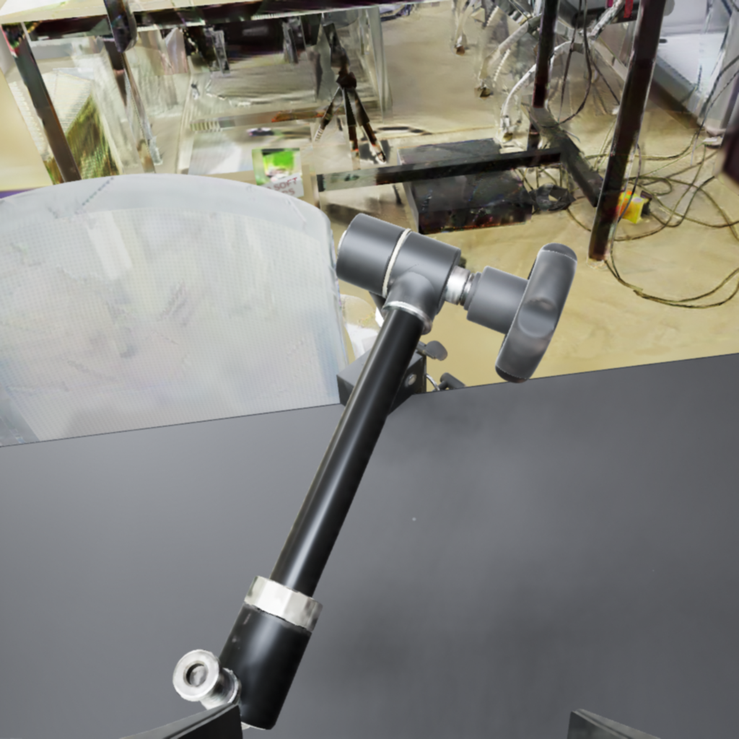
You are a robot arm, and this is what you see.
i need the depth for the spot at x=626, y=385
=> 572 millimetres.
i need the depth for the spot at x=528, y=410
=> 558 millimetres.
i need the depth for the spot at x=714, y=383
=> 568 millimetres.
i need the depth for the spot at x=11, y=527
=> 505 millimetres.
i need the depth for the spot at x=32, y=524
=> 506 millimetres.
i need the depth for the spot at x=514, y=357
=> 306 millimetres.
